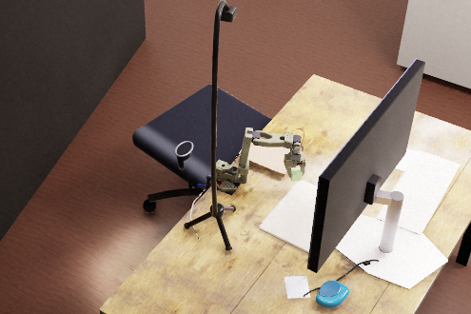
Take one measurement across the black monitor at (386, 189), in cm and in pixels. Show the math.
Real span ≈ 64.0 cm
Edge pixels: (375, 276), (401, 76)
Span in the image = √((401 - 375)² + (276 - 76)²) = 202 px
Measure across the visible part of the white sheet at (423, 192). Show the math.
Real span ≈ 14.9 cm
Edge pixels: (400, 180), (439, 201)
Span in the image = √((439 - 400)² + (201 - 180)²) = 44 px
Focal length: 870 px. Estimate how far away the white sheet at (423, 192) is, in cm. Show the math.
Distance = focal length · real span / span in the image = 870 · 14.9 / 44 = 294.6 cm
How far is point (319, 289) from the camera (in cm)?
272.8
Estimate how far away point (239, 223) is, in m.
2.958
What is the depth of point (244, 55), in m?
4.658
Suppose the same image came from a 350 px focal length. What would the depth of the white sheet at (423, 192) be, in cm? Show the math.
Distance = focal length · real span / span in the image = 350 · 14.9 / 44 = 118.5 cm
